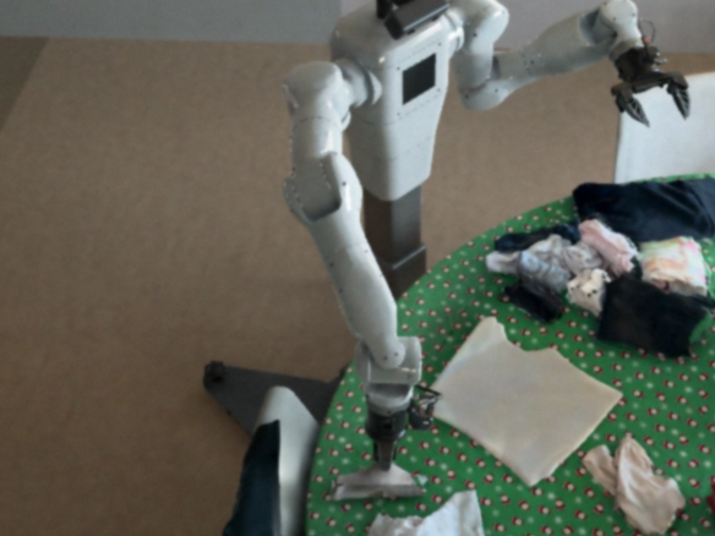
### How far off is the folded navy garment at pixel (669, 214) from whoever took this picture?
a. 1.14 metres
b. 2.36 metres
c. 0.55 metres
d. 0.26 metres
b. 2.36 metres

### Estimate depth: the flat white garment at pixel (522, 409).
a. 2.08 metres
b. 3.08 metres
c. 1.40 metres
a. 2.08 metres

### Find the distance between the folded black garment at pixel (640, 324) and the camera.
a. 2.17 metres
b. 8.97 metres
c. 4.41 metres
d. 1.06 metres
a. 2.17 metres

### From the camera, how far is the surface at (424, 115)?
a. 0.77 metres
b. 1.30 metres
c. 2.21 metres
c. 2.21 metres

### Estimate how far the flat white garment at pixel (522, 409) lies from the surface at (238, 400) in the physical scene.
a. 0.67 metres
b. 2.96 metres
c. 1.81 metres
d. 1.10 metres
d. 1.10 metres

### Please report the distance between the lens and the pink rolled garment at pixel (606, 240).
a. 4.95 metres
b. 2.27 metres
b. 2.27 metres

